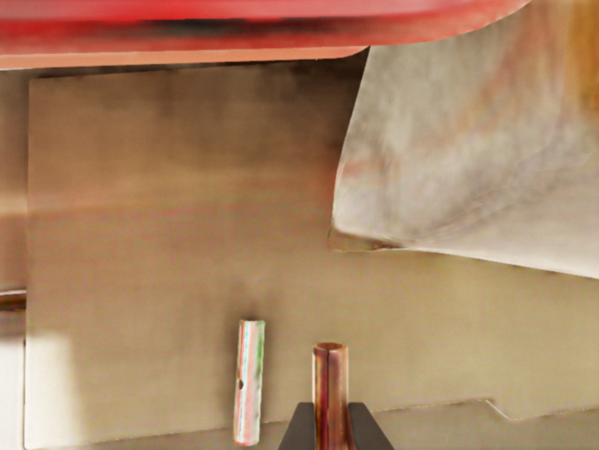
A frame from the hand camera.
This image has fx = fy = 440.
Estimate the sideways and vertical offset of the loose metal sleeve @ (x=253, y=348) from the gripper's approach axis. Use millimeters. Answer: Shift 24 mm left and 14 mm down.
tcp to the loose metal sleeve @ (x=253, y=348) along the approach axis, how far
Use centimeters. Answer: It's 4.2 cm.
